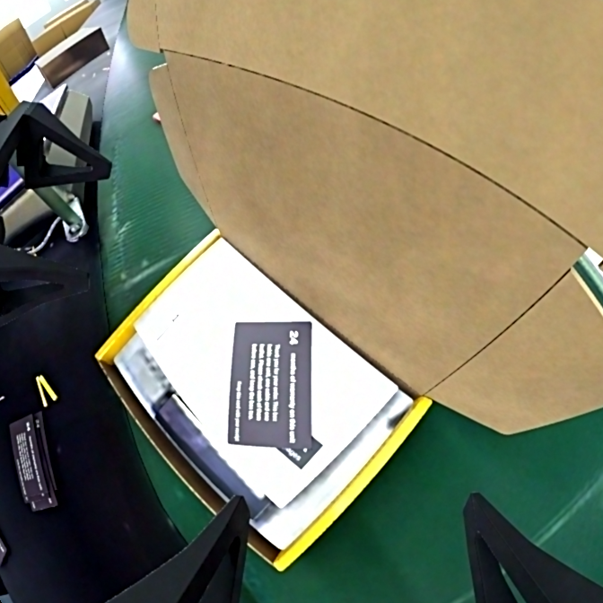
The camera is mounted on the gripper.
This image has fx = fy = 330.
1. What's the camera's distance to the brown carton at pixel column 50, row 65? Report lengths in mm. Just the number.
590
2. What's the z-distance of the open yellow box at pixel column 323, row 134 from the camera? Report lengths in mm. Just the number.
90
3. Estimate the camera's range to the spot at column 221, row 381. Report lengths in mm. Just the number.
206
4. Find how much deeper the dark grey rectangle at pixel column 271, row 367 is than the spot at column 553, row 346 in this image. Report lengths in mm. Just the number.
128
